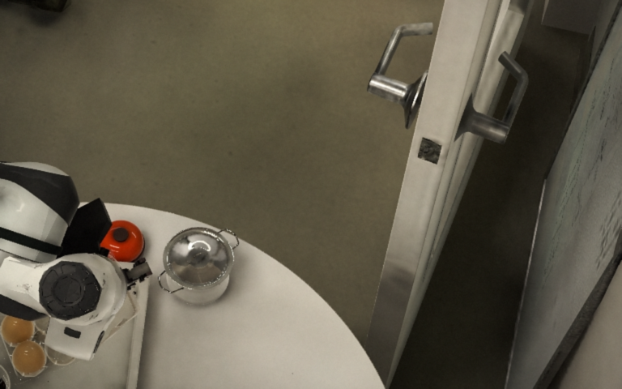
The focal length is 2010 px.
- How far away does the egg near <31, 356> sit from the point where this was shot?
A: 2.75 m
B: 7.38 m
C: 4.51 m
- A: 2.75 m
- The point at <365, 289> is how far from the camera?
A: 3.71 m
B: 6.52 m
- A: 3.71 m
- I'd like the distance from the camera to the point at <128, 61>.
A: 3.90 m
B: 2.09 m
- A: 3.90 m
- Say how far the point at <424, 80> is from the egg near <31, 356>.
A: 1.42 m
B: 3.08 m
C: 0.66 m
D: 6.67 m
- C: 0.66 m
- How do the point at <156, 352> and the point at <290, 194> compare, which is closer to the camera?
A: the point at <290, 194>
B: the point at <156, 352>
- B: the point at <156, 352>
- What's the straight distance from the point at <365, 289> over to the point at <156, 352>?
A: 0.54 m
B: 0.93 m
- B: 0.93 m
